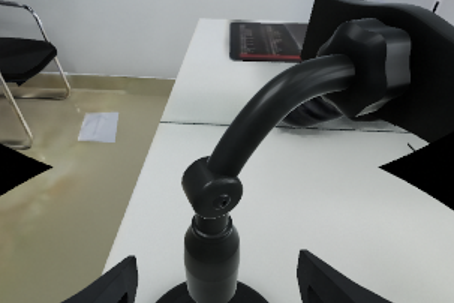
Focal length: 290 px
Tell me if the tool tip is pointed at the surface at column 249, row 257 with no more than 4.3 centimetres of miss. no
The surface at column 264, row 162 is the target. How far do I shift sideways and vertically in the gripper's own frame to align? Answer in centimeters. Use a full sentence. The alignment correction needed for the surface at column 264, row 162 in the tool frame is 6.2 centimetres to the right and 5.6 centimetres down.
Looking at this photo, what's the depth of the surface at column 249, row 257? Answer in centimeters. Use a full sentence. The depth of the surface at column 249, row 257 is 27.0 centimetres.
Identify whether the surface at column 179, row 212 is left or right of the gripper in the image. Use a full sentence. Aligning the TCP with the surface at column 179, row 212 requires a shift to the left.
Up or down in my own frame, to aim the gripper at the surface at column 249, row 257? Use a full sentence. To aim directly at the surface at column 249, row 257, the end effector must shift, in its own frame, down.
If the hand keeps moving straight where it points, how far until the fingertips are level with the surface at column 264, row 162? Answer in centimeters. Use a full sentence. The forward distance from the fingertips along the gripper's pointing direction to the surface at column 264, row 162 is 24.6 centimetres.
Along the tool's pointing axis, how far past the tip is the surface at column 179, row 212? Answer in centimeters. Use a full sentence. The remaining forward travel before the fingers are even with the surface at column 179, row 212 is 16.7 centimetres.
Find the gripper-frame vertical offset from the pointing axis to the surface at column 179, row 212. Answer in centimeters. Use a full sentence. The up/down move of the end effector in its own frame that lines it up with the surface at column 179, row 212 is 8.0 centimetres down.
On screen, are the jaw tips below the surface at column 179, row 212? Yes.
